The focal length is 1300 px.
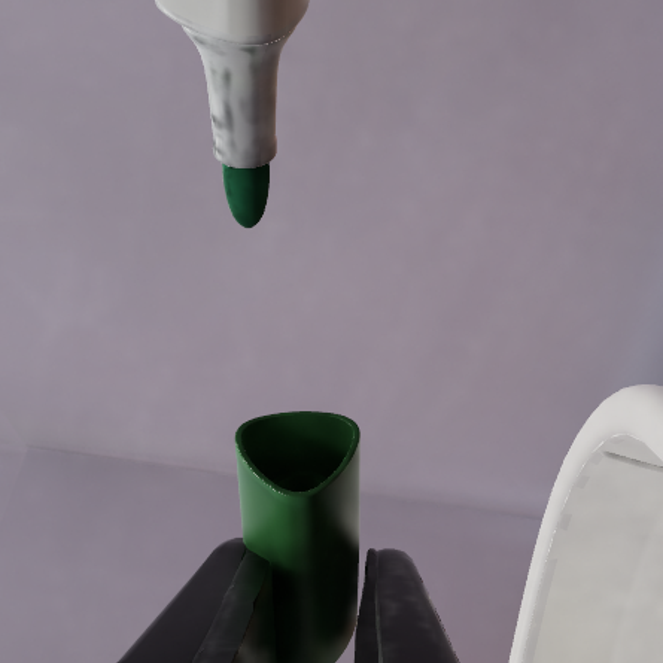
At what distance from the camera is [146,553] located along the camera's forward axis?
2.925 ft

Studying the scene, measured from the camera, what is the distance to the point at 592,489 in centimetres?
34.2

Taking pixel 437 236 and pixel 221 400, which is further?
pixel 221 400

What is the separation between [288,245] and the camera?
84.2 centimetres

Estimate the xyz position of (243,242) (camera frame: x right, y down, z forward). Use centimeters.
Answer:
(-5.6, -5.7, 84.3)

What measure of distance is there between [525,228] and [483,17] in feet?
0.47

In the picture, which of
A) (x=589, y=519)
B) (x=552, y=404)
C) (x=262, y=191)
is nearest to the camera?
(x=262, y=191)

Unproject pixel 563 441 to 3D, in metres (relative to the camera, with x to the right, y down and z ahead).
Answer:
(0.167, 0.079, 0.924)

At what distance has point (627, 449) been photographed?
1.037 ft

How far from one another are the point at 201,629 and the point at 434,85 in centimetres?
68.0

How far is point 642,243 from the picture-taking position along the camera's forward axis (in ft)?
2.69

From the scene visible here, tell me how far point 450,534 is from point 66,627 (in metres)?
0.28

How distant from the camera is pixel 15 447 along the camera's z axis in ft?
3.14

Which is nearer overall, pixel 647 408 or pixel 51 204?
pixel 647 408

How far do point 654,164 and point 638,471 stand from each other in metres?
0.49

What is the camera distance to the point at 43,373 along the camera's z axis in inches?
36.11

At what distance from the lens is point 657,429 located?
26.5 centimetres

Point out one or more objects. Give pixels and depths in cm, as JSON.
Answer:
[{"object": "green pen cap", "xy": [312, 627], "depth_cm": 14.0}]
